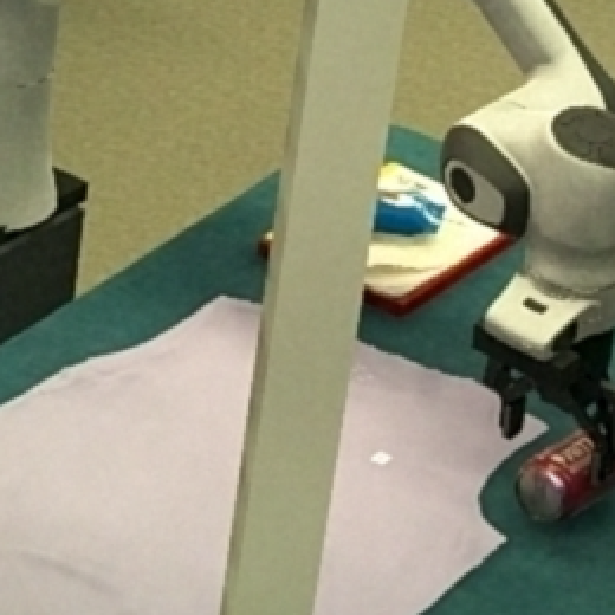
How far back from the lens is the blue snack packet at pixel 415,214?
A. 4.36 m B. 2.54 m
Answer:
A
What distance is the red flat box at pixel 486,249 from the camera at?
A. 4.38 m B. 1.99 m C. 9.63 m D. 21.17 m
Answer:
A
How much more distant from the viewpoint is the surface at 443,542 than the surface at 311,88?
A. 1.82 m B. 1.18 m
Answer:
B
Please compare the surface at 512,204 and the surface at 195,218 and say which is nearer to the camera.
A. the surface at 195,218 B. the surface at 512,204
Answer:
B
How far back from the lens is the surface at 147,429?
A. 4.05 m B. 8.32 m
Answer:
A
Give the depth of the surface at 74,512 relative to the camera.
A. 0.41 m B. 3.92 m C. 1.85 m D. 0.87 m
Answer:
B
